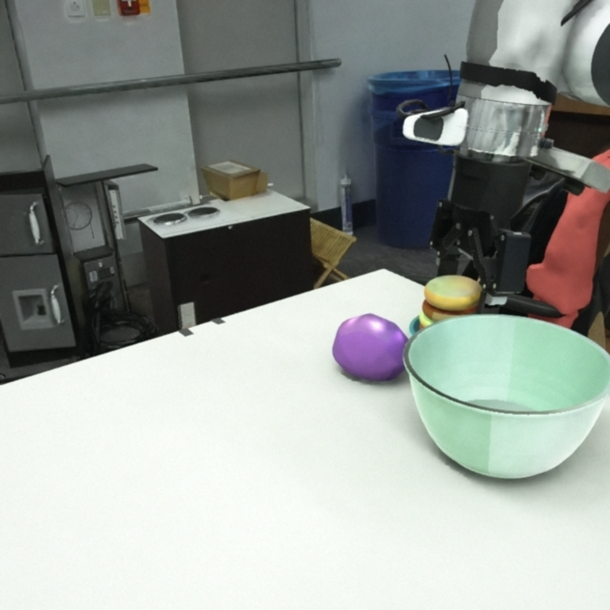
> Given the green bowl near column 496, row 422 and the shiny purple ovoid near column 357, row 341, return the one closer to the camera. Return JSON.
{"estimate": "green bowl"}
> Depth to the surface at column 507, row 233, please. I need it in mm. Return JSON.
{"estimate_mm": 585}
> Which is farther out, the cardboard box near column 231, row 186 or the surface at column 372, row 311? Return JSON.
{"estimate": "cardboard box near column 231, row 186"}
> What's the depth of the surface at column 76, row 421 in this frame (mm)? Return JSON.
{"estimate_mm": 596}
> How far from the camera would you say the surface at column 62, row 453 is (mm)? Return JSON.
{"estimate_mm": 551}
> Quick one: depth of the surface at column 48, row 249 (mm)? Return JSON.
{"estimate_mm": 2141}
